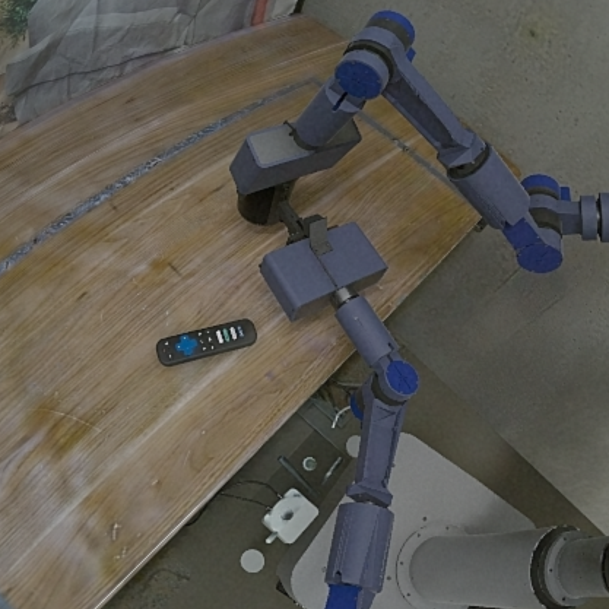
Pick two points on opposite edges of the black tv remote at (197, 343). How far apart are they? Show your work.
Actual size ≈ 13.9 cm
Endpoints: (157, 354), (255, 330)
Apparent size = √((255 − 157)² + (354 − 330)²) = 101 px
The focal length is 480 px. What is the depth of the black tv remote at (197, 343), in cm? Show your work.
Depth = focal length × actual size / apparent size = 480 × 13.9 / 101 = 66.1 cm
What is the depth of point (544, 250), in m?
0.597
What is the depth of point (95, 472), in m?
0.515
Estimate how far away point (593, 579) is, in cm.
58.4
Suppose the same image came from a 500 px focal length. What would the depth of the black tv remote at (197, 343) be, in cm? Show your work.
Depth = focal length × actual size / apparent size = 500 × 13.9 / 101 = 68.8 cm
